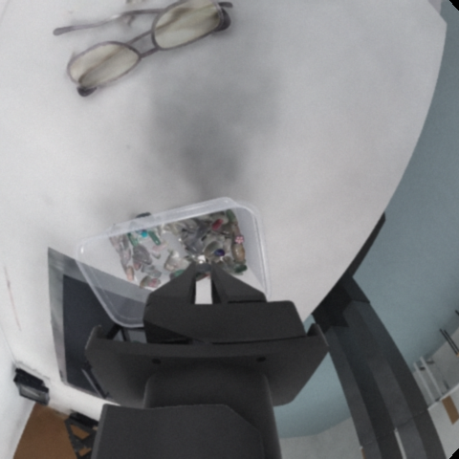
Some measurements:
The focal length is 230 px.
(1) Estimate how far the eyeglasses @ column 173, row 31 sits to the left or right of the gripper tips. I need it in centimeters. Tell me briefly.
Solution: 2.3 cm left, more or less.
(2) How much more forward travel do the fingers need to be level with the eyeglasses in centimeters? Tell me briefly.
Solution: 3.5 cm more.
